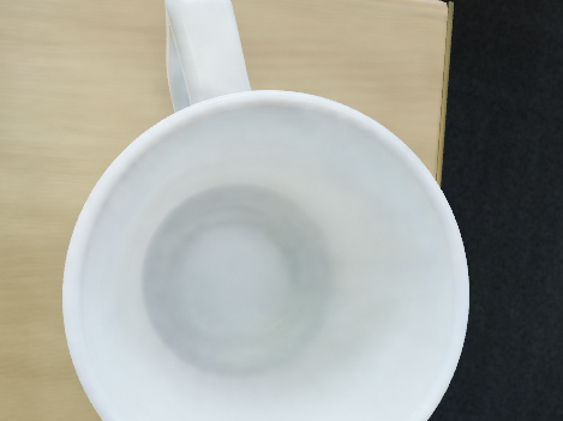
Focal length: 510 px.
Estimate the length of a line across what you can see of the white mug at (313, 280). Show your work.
True size ≈ 9.4 cm
Edges: (91, 192), (464, 340)
Size in pixels = sqrt((464 - 91)^2 + (340 - 192)^2) = 401 px
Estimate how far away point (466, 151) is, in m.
1.004
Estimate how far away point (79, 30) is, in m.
0.195
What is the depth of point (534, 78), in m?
1.022
